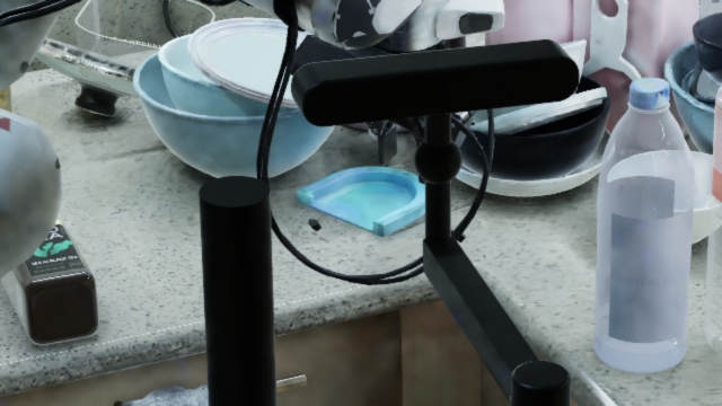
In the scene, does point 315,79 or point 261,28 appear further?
point 261,28

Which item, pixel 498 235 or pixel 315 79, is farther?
pixel 498 235

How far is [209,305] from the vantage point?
1.319m

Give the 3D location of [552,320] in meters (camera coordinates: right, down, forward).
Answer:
(0.169, 0.104, 2.347)

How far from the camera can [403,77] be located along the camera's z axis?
5.211ft

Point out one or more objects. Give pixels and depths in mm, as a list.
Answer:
- water bottle [637, 174]: 2179 mm

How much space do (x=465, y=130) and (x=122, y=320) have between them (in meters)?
0.353

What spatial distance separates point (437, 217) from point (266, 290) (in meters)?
0.339

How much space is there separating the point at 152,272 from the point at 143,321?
0.308ft

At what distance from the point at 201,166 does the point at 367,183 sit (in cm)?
16.3

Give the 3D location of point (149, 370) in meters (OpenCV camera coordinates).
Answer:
(-0.190, 0.151, 2.385)

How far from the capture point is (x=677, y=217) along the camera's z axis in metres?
2.197

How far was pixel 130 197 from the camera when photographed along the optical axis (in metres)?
2.578

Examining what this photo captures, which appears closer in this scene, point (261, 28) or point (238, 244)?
point (238, 244)

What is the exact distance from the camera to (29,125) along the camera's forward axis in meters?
1.621

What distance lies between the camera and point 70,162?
2.651 metres

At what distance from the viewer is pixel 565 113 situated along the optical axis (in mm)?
2619

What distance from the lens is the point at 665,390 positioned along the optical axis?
223.5cm
